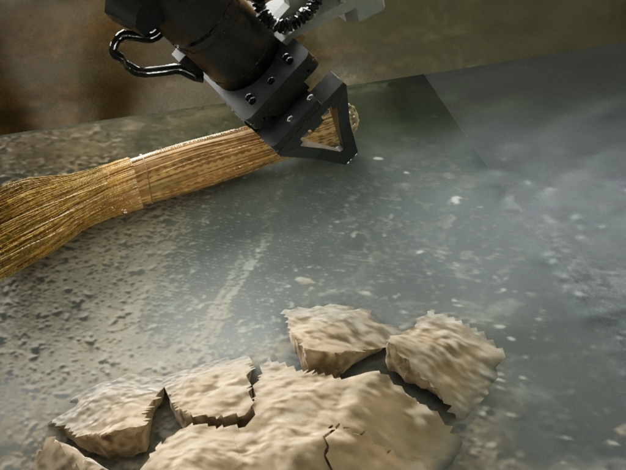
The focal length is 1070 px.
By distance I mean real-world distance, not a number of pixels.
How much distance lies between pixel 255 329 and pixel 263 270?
2.48 inches

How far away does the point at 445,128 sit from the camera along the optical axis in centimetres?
87.4

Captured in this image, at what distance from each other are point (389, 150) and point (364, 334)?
22.8cm

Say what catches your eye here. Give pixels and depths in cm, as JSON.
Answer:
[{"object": "straw hand broom", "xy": [108, 188], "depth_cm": 76.1}, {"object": "beige jagged chunk", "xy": [102, 416], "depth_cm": 60.9}]

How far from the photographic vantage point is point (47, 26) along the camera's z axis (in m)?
0.990

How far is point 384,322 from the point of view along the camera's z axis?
689 mm

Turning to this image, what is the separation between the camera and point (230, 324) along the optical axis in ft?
2.274

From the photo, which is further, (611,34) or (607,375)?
(611,34)

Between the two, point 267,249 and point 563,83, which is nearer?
point 267,249

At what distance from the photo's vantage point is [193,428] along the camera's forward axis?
582 millimetres

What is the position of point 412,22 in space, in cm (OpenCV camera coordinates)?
(10.2, -21.7, 109.1)

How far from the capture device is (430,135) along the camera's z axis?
86.7 centimetres

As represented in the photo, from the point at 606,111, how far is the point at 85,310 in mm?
459

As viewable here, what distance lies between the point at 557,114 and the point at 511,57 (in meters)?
0.273

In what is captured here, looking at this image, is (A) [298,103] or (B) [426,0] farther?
(B) [426,0]

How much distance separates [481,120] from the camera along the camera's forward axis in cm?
88.3

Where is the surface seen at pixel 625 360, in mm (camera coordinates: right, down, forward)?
(192, 77, 655)

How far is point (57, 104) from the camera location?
1.039m
